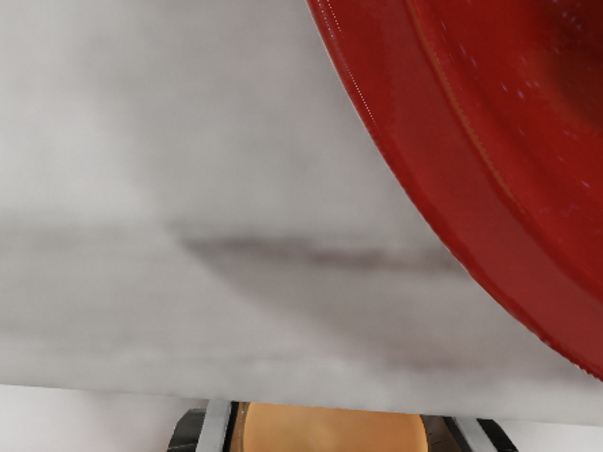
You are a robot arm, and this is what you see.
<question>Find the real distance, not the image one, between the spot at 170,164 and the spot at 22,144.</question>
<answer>3.0 cm.</answer>
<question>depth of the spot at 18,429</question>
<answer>12.6 cm.</answer>
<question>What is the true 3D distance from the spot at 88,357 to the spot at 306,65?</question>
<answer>6.8 cm.</answer>
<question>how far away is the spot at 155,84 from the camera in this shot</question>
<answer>8.8 cm.</answer>
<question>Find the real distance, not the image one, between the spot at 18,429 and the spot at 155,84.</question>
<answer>11.0 cm.</answer>
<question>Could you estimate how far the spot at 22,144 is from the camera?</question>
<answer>9.2 cm.</answer>
